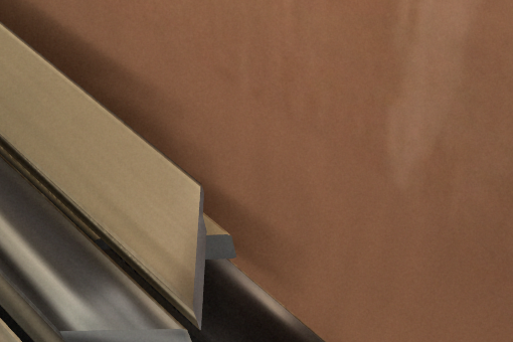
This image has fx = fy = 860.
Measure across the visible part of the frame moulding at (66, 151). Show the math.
Real size ≈ 2.9 cm
Endpoints: (39, 181), (107, 108)
Apparent size = √((107 - 39)² + (181 - 108)²) = 100 px
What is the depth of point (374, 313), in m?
0.253
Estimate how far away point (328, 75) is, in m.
0.200
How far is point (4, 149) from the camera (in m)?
0.260
